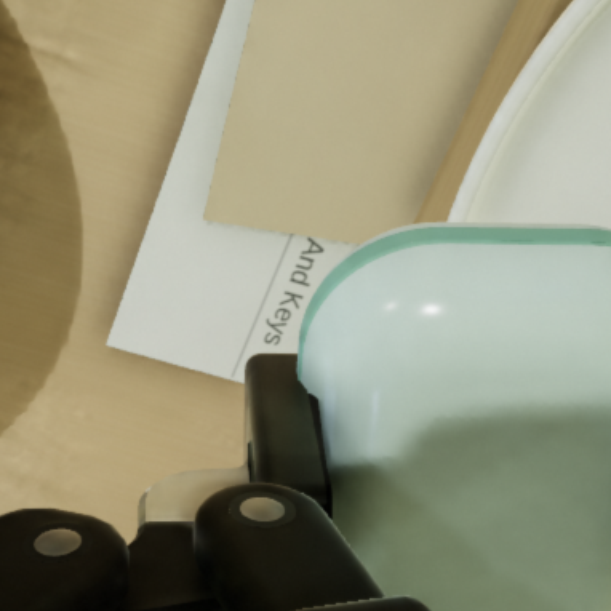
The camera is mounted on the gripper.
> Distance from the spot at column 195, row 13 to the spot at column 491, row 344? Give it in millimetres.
190 millimetres
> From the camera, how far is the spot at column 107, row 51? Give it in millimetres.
315 millimetres
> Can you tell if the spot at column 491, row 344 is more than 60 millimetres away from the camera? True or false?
true
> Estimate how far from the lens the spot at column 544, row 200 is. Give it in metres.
0.292 metres
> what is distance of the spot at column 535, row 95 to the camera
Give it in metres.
0.273 metres
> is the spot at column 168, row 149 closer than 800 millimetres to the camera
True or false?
true
